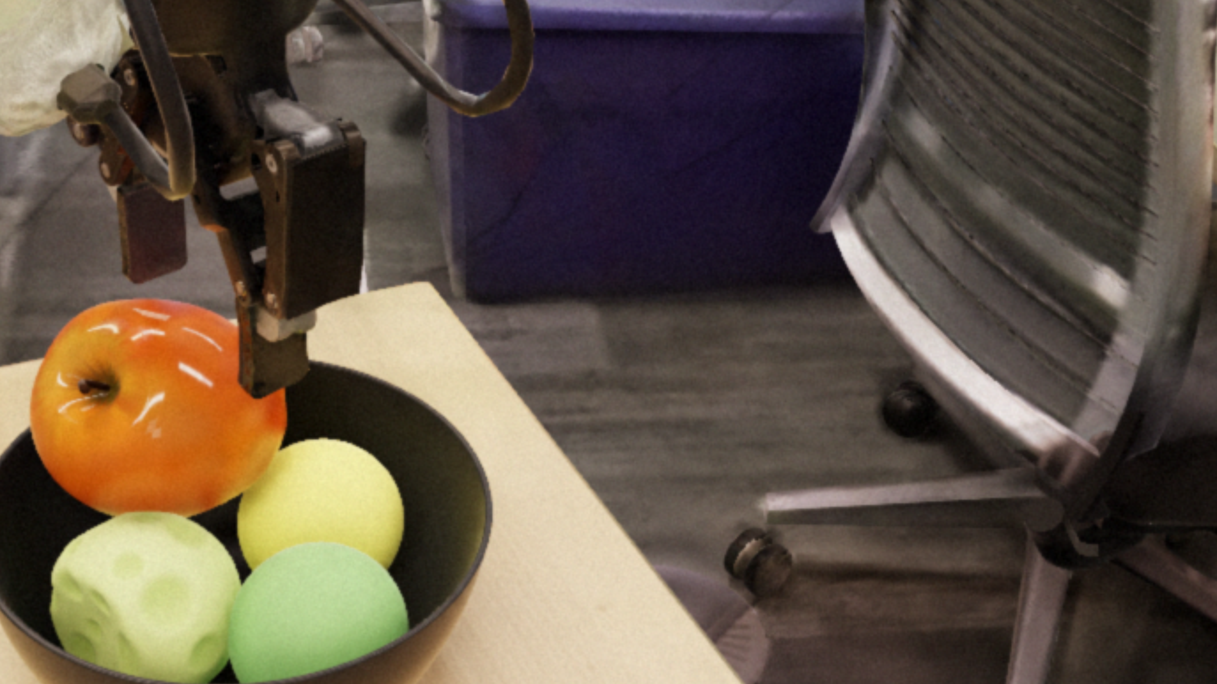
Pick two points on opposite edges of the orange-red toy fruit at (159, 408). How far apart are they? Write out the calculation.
Physical size ≈ 8.5 cm
Edge pixels: (30, 408), (285, 408)
Size in the image = 285 − 30 = 255 px
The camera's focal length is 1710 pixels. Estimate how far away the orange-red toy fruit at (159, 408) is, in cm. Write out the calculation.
Distance from the camera = focal length × physical size ÷ size in the image = 1710 × 8.5 ÷ 255 = 57.0 cm
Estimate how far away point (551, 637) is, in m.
0.631
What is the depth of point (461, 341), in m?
0.783
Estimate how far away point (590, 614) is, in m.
0.643
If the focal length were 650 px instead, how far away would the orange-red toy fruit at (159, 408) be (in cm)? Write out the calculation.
Distance from the camera = focal length × physical size ÷ size in the image = 650 × 8.5 ÷ 255 = 21.7 cm
